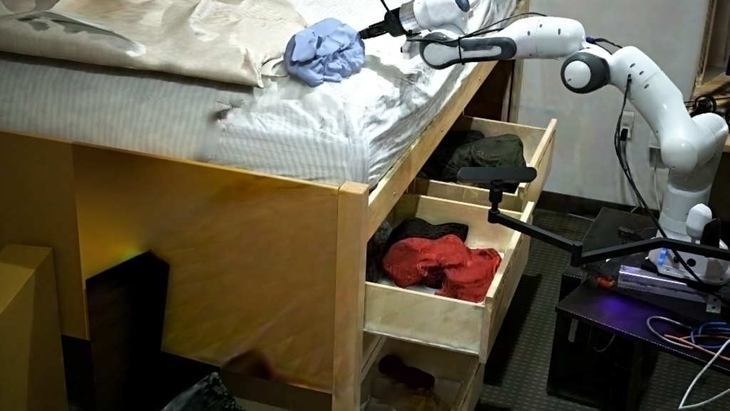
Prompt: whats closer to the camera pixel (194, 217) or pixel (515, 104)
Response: pixel (194, 217)

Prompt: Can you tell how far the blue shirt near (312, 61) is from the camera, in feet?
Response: 10.3

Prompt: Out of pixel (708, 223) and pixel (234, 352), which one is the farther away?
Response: pixel (234, 352)

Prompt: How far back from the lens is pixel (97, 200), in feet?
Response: 10.6

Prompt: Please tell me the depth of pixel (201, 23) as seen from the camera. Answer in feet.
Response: 11.1

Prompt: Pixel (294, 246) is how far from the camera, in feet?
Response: 10.1

